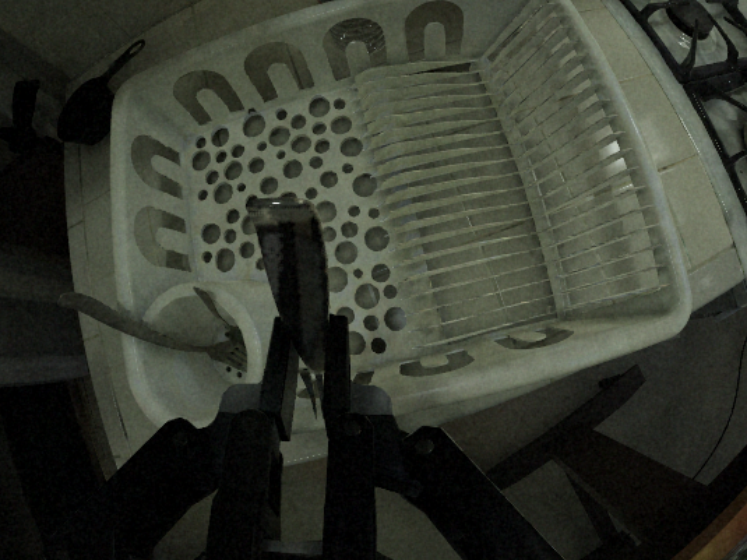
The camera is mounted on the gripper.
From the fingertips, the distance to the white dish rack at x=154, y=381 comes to 23cm.
